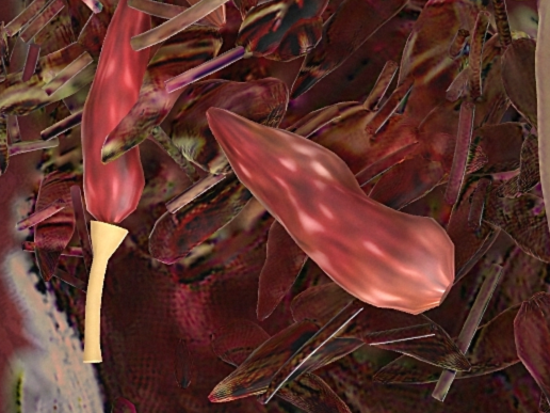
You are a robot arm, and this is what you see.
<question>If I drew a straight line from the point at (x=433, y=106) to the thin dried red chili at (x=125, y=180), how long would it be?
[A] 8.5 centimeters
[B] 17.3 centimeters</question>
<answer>A</answer>
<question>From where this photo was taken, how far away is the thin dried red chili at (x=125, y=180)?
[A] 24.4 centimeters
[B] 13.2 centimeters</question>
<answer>A</answer>
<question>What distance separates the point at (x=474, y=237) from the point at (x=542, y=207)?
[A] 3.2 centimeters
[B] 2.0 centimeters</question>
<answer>B</answer>
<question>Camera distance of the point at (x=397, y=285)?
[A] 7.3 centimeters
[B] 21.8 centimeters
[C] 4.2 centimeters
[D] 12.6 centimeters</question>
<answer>B</answer>
